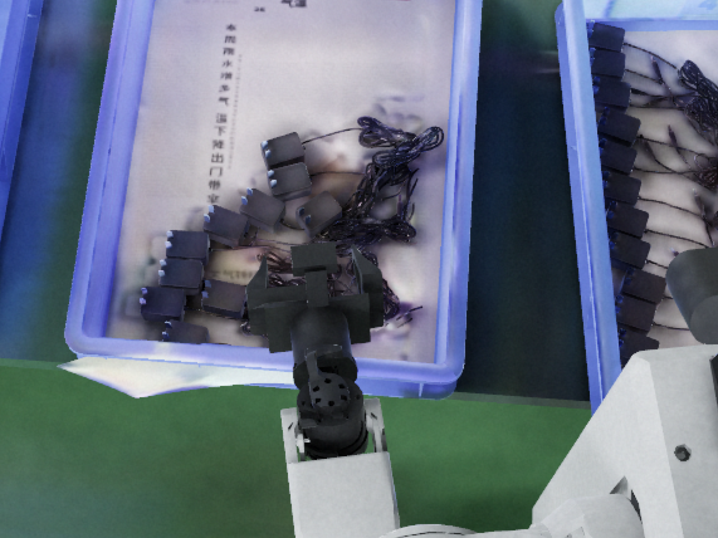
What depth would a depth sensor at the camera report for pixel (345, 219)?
about 1.61 meters
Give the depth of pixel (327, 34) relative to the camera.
about 1.72 meters
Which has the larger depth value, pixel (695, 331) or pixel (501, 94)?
pixel (501, 94)
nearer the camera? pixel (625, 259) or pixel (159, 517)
pixel (625, 259)
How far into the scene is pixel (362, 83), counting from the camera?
about 1.70 meters
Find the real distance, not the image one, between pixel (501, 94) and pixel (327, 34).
about 0.23 meters
